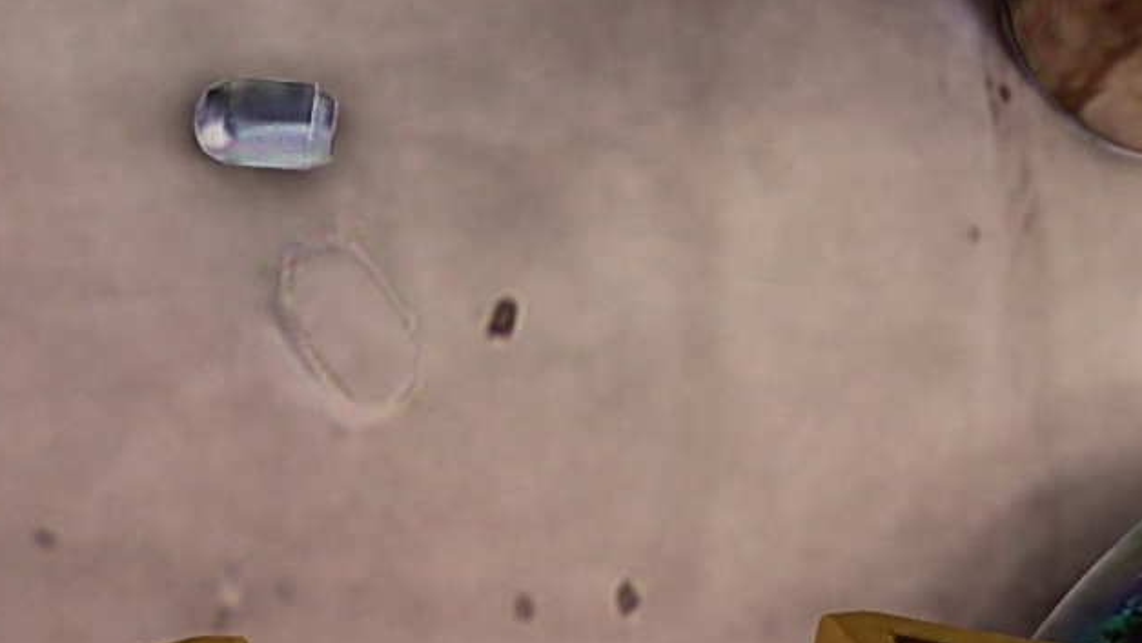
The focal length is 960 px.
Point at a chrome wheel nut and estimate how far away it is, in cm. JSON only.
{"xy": [232, 121], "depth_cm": 19.0}
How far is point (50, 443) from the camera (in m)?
0.186
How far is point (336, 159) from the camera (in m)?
0.212
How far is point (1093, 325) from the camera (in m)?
0.240
